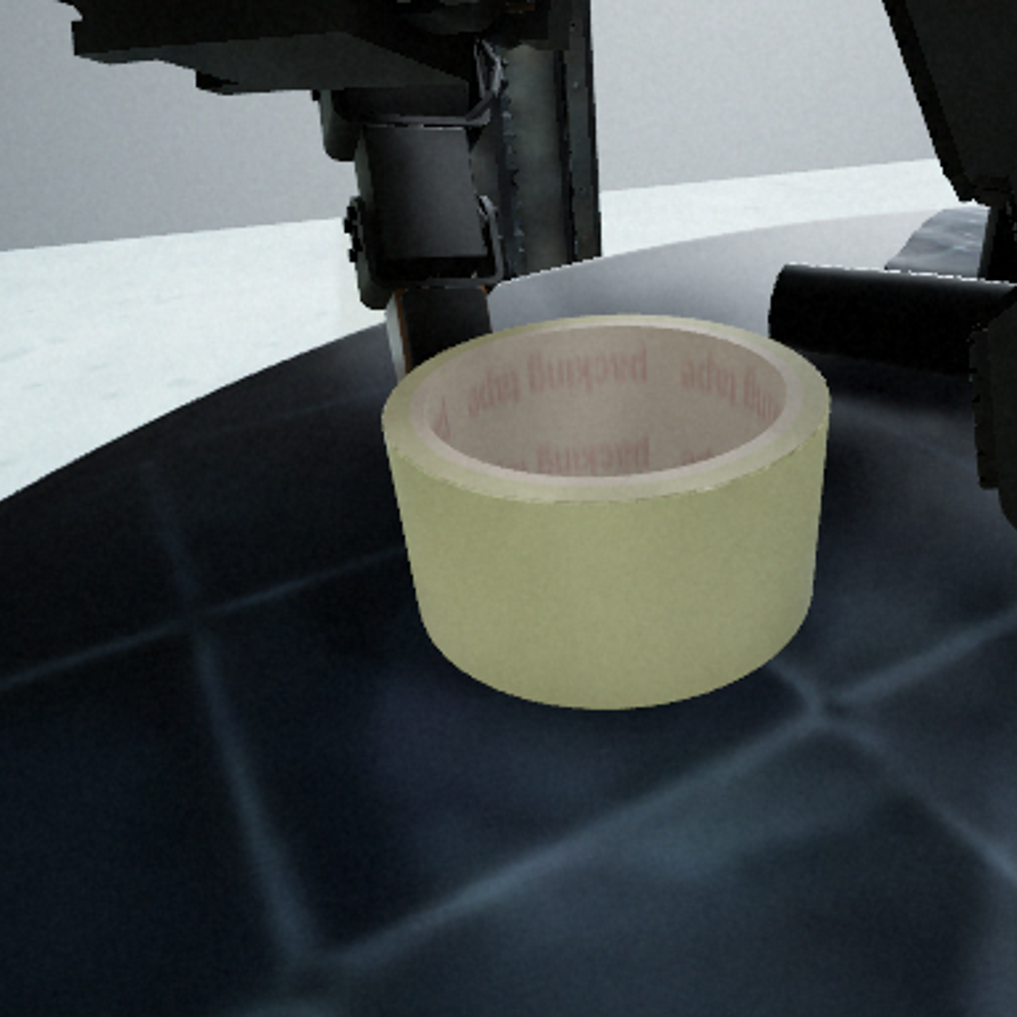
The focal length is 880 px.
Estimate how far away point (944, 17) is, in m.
0.101
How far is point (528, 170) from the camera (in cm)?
74.9
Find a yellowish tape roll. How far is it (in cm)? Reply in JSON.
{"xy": [631, 440], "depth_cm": 23.6}
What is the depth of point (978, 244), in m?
0.416
